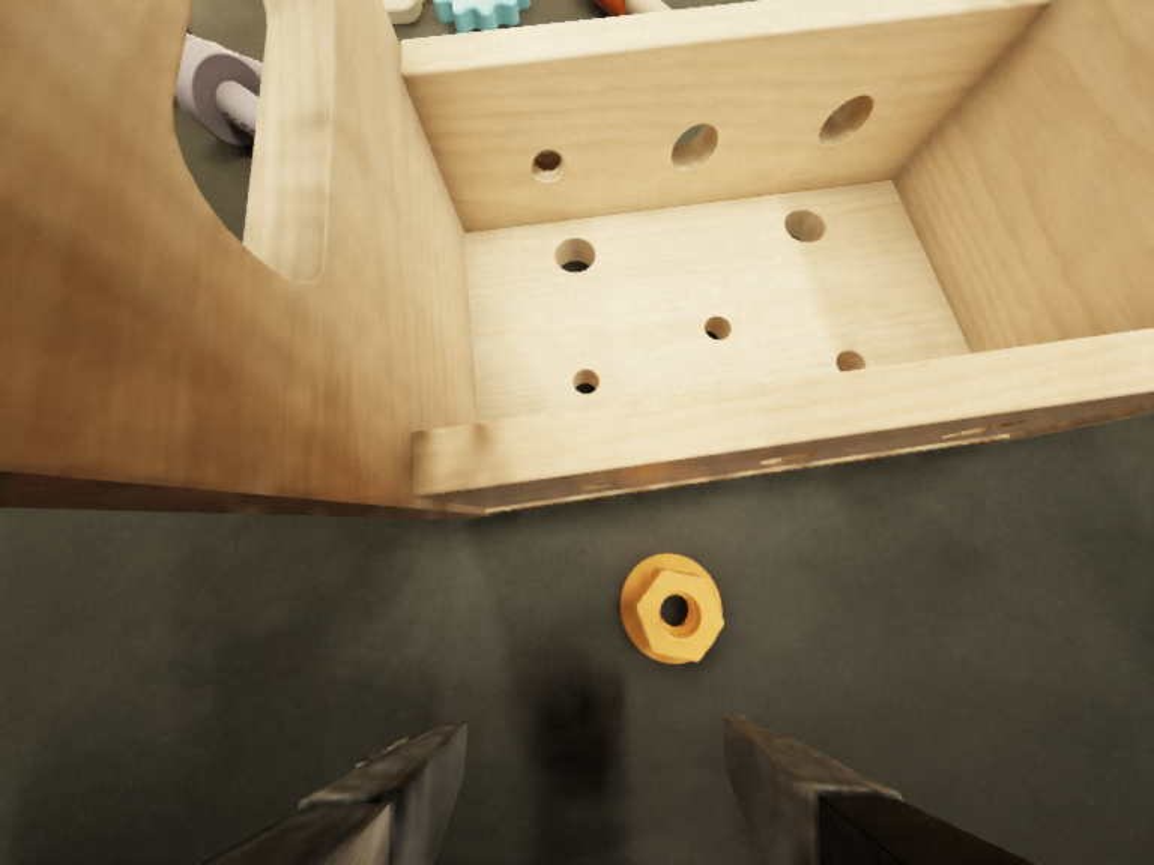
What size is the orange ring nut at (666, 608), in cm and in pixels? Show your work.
True span ~ 3.2 cm
Edges: (620, 608), (720, 608)
Span in pixels = 720 - 620 = 100 px
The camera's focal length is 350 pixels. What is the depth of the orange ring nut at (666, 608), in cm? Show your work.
Depth = focal length * true span / span in pixels = 350 * 3.2 / 100 = 11.2 cm
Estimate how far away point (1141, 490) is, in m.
0.130
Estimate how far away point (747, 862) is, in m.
0.104
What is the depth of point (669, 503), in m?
0.130
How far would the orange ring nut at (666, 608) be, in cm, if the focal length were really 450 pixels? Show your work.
Depth = focal length * true span / span in pixels = 450 * 3.2 / 100 = 14.4 cm
